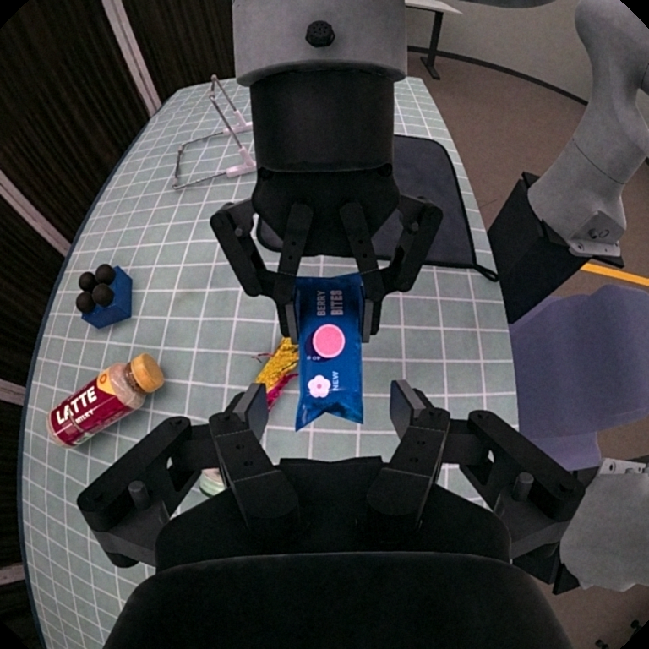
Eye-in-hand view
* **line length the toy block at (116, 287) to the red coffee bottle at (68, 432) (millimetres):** 186
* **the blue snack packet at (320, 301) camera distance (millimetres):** 218
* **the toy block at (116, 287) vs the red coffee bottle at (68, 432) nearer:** red coffee bottle
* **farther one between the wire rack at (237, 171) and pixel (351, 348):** wire rack at (237, 171)
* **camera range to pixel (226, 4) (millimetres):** 555
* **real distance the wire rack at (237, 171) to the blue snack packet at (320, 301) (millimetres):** 330
